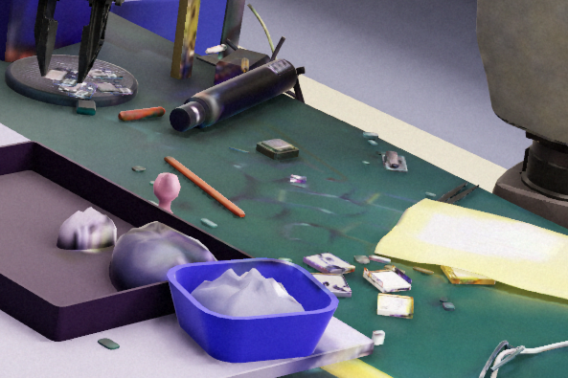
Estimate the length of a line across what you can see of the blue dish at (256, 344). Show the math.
True size ≈ 11.9 cm
Edges: (176, 316), (338, 303)
Size in pixels = √((338 − 176)² + (316 − 303)²) = 163 px
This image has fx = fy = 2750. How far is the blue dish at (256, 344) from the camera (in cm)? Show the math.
Distance = focal length × true size / size in pixels = 2750 × 11.9 / 163 = 200.8 cm
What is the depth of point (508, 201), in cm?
241.5
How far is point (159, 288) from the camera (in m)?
2.04
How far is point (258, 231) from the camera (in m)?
2.27
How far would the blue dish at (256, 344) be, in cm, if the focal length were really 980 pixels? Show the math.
Distance = focal length × true size / size in pixels = 980 × 11.9 / 163 = 71.5 cm
